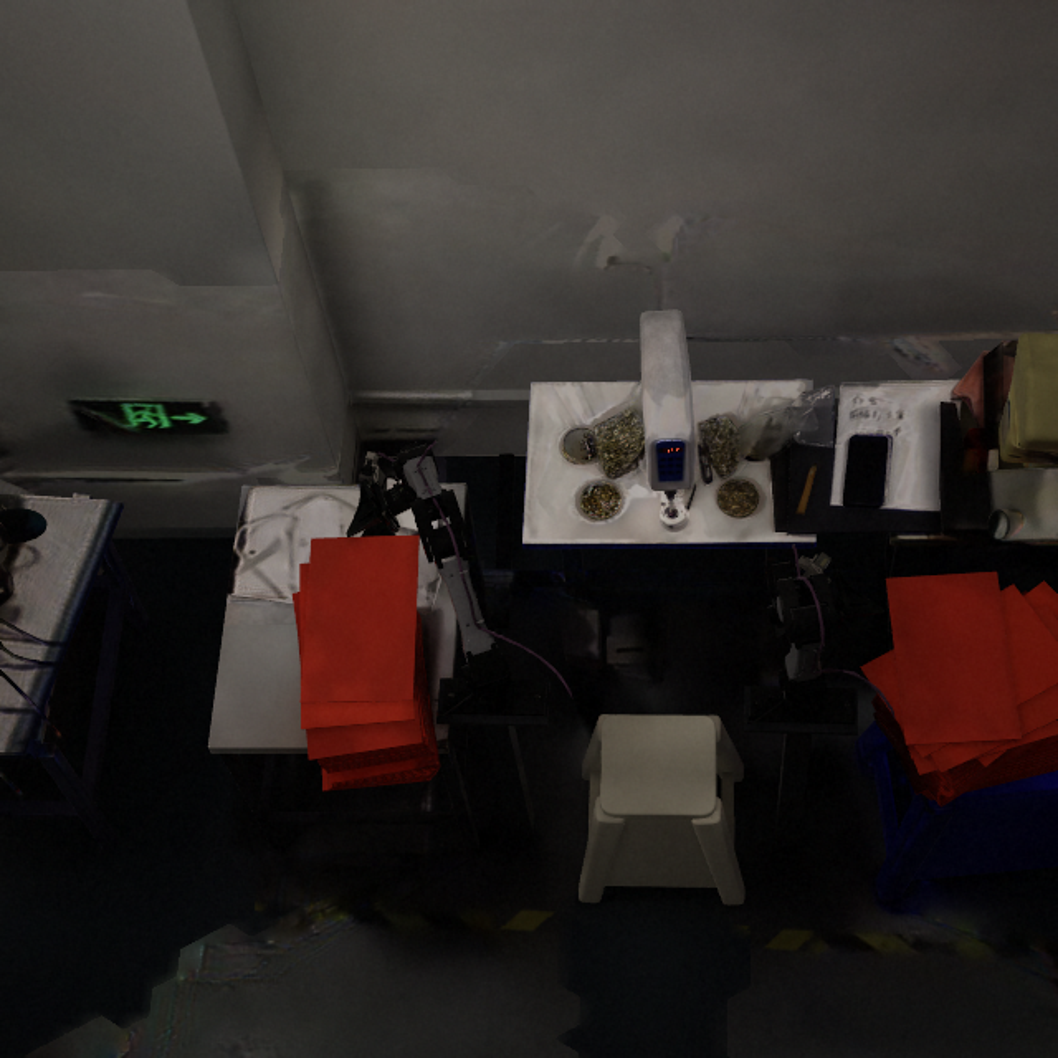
Let's figure out how wide the red board @ 361,624 is. 0.7 ft
Distance between the red board @ 361,624 and the crumpled clear plastic bag @ 817,414 please 3.5 ft
how far away is the crumpled clear plastic bag @ 817,414 from the camera in this shot 14.4 ft
